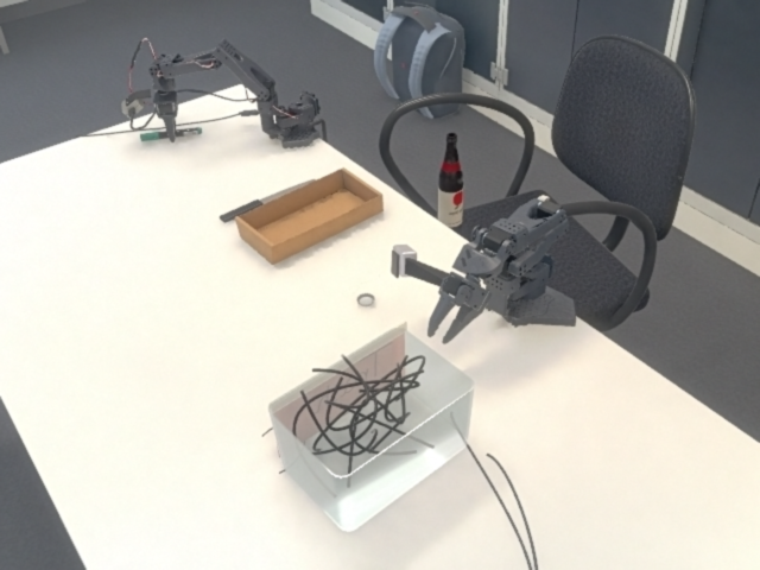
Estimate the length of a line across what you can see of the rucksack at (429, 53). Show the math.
Physical span ≈ 37.0 cm
Edges: (375, 49), (464, 57)
Span in the image = √((464 - 375)² + (57 - 49)²) = 89 px
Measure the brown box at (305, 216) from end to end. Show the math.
Physical span ≈ 26.2 cm
Edges: (248, 243), (371, 186)
Span in the image = √((371 - 248)² + (243 - 186)²) = 136 px
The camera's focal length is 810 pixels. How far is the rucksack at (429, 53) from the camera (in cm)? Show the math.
Depth = focal length · physical span / span in the image = 810 · 37.0 / 89 = 336.7 cm
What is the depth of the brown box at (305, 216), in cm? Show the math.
Depth = focal length · physical span / span in the image = 810 · 26.2 / 136 = 156.0 cm
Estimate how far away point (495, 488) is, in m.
1.049
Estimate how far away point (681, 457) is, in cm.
107.5
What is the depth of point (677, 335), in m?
2.327
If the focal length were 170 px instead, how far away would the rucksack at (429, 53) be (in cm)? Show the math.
Depth = focal length · physical span / span in the image = 170 · 37.0 / 89 = 70.7 cm
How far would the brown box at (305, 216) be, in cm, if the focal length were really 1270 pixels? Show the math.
Depth = focal length · physical span / span in the image = 1270 · 26.2 / 136 = 244.7 cm
